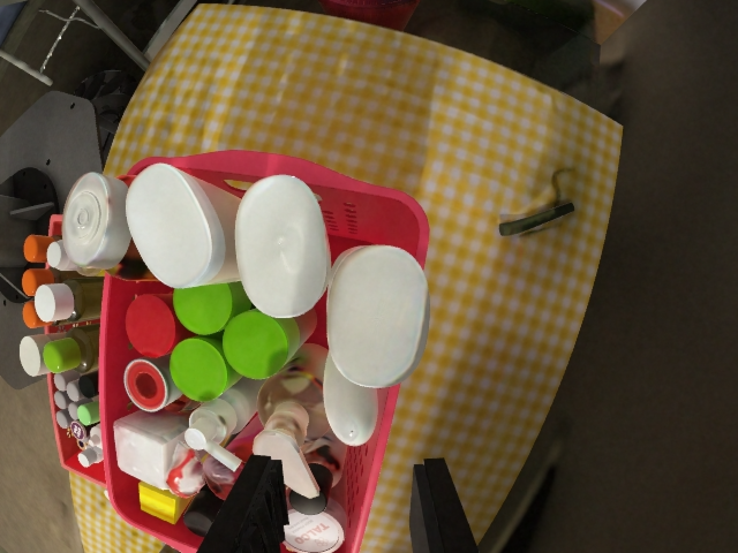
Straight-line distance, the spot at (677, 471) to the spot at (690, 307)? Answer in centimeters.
~21.2 centimeters
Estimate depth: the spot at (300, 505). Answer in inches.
Its depth is about 7.4 inches.
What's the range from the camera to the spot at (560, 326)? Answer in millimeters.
325 millimeters from the camera.
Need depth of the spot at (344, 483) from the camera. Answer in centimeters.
Around 25.4 centimeters.
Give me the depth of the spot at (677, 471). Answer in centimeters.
That's 27.0 centimeters.
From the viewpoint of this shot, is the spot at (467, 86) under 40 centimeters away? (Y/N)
Y
